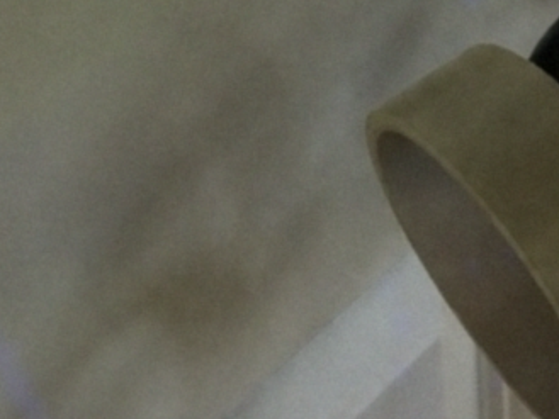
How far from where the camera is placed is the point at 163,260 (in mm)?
303

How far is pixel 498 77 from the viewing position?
0.244 metres

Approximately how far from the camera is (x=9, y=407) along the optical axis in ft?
0.945

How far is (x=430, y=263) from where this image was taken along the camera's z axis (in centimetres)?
30.4

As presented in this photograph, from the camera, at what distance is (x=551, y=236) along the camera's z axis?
22.6 cm

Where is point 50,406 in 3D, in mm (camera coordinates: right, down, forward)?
(-49, 42, 297)

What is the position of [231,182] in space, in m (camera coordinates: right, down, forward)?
(-0.011, -0.006, 0.308)

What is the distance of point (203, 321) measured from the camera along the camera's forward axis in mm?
324

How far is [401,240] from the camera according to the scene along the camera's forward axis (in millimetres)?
375

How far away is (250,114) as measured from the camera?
30.1cm

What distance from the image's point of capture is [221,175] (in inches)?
11.96
